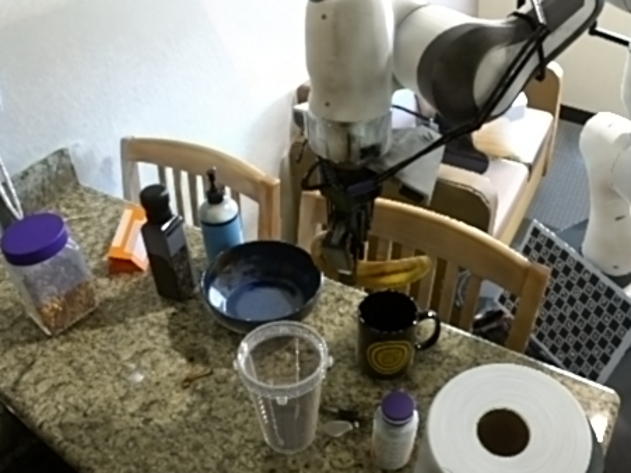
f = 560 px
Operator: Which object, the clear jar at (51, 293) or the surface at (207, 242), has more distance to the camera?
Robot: surface at (207, 242)
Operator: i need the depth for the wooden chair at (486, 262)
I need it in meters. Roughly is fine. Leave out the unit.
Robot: 0.90
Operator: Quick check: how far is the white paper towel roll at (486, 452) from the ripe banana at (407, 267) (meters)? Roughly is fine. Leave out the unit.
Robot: 0.35
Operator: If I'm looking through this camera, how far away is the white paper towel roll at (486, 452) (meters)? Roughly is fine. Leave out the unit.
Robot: 0.37
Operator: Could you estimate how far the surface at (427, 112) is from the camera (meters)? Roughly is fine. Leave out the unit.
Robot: 2.43
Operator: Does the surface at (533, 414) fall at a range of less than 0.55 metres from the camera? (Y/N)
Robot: Y
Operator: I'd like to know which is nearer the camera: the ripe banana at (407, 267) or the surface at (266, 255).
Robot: ripe banana at (407, 267)
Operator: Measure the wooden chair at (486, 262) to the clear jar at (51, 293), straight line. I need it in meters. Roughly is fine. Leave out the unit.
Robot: 0.70
